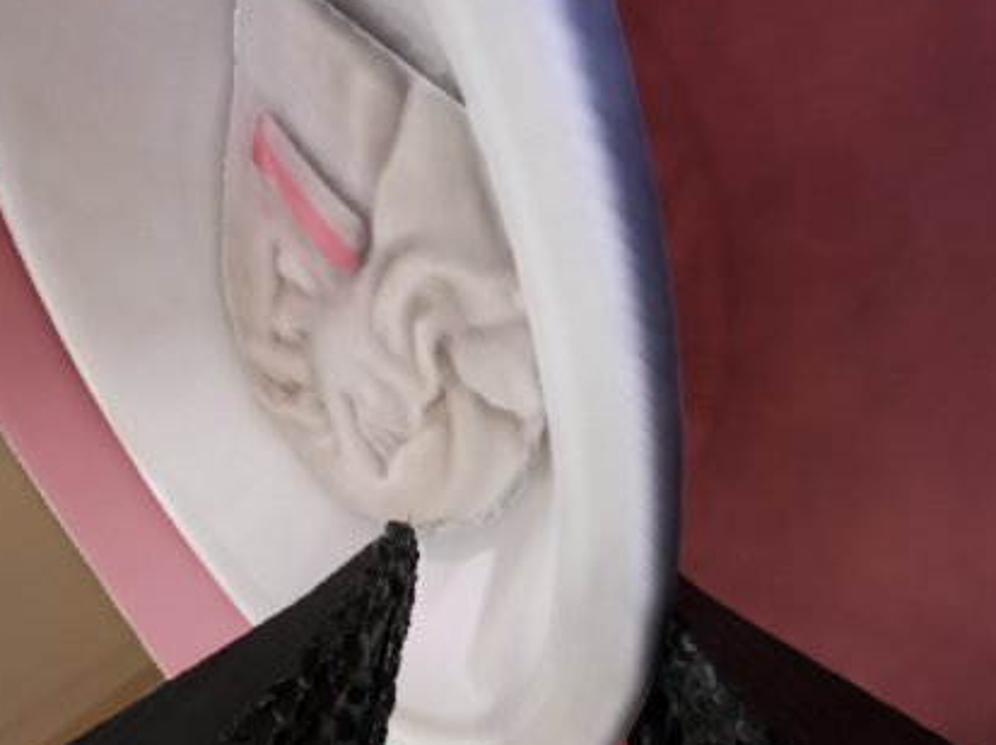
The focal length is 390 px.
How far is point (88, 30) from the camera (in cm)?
17.2
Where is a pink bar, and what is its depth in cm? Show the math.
Pixel: (293, 189)
Opposite edges: (253, 134), (359, 257)
Size in pixels = √((359 − 253)² + (257 − 134)²) = 162 px
Actual size ≈ 8.2 cm
Depth = focal length × actual size ÷ size in pixels = 390 × 8.2 ÷ 162 = 19.7 cm
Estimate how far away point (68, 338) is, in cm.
25.3
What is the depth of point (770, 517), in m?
0.102
